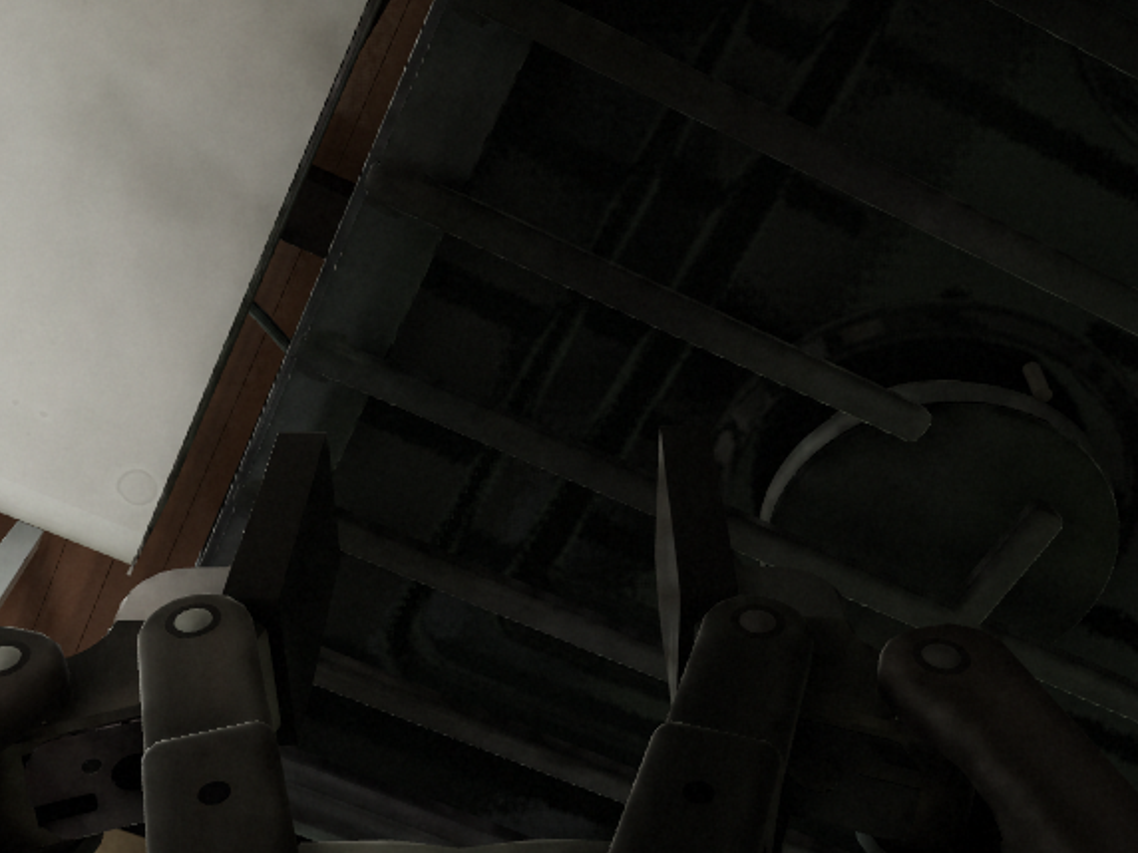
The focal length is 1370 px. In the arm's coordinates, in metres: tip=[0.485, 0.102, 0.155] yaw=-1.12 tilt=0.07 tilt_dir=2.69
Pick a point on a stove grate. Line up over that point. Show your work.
Stove grate: pixel (347, 335)
Spot straight below the gripper: (564, 85)
Gap right in the image ≈ -0.053 m
Gap up in the image ≈ -0.053 m
Image right, in the arm's axes = (cos(yaw), sin(yaw)) = (cos(-1.12), sin(-1.12)) = (0.436, -0.900)
Image up, in the arm's axes = (-sin(yaw), cos(yaw)) = (0.900, 0.436)
Move = gap right × image right + gap up × image up = -0.053 × (0.436, -0.900) + (-0.053) × (0.900, 0.436) = (-0.071, 0.025) m
Target = tip + move = (0.485, 0.102) + (-0.071, 0.025) = (0.414, 0.127) m
Distance to move = √((-0.071)² + 0.025²) = 0.075 m
Already lined up (within 0.02 m)? 0.075 ≥ 0.02, so no
